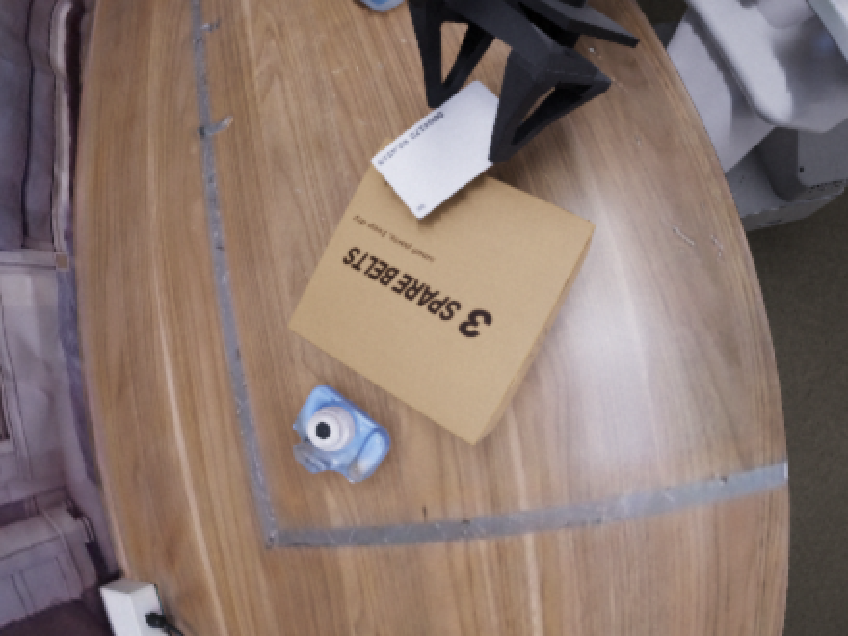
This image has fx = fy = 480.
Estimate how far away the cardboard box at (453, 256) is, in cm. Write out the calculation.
Real size: about 14.9 cm
Endpoints: (386, 391), (493, 178)
Apparent size = sqrt((493 - 386)^2 + (391 - 178)^2) = 238 px
Depth = focal length * real size / apparent size = 480 * 14.9 / 238 = 30.1 cm
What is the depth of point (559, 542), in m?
0.332
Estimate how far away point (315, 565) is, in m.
0.422
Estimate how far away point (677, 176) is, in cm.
29.1
